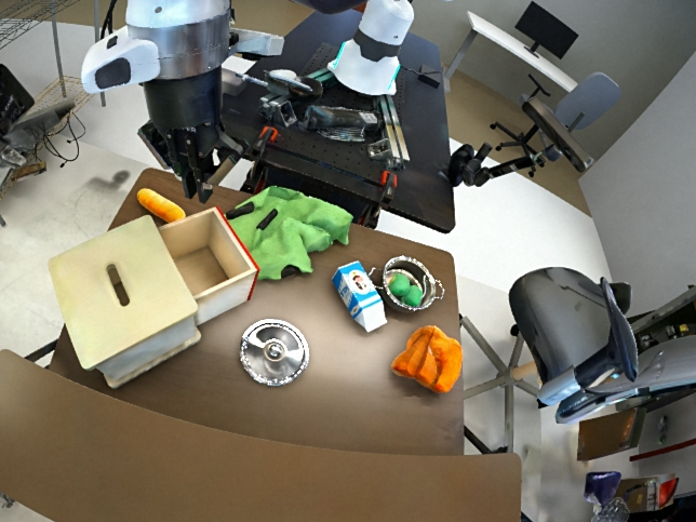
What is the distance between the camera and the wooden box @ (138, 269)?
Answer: The camera is 0.345 m from the wooden box @ (138, 269).
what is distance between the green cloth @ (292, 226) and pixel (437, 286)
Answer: Around 0.287 m, point to point.
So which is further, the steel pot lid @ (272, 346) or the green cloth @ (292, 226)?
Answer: The green cloth, by depth.
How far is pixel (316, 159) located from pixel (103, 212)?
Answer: The distance is about 1.091 m.
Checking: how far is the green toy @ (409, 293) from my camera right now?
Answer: I'd estimate 0.559 m.
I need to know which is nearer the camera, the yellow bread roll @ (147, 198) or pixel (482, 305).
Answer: That's the yellow bread roll @ (147, 198).
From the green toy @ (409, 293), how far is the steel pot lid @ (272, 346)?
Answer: roughly 0.237 m
